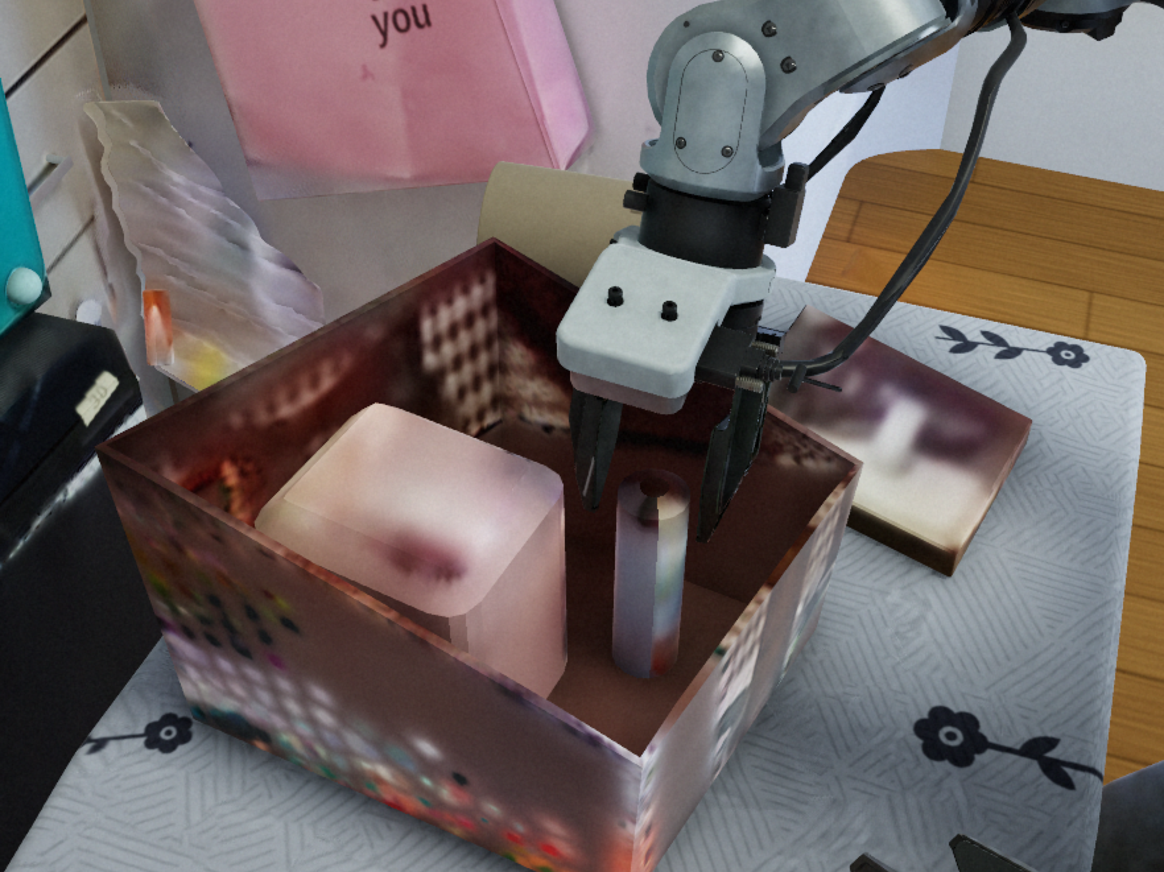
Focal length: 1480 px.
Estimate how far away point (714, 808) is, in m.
0.61
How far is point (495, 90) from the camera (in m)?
1.31
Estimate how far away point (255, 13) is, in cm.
132.7
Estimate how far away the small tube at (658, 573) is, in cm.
63.1
